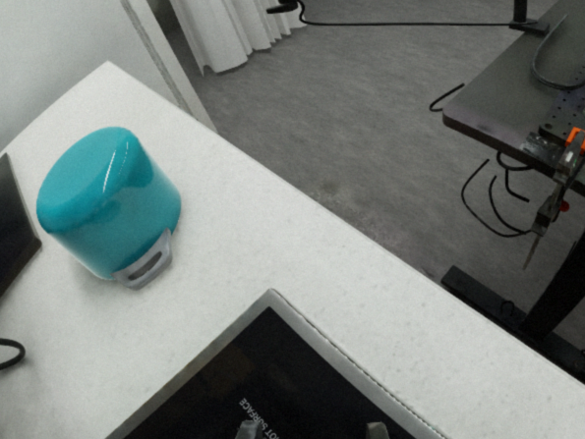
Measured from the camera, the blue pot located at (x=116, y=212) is 24.2 centimetres away.
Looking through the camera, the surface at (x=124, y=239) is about 25.6 centimetres away.
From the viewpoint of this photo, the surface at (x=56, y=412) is 22.2 centimetres away.
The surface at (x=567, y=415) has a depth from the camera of 13.5 centimetres.
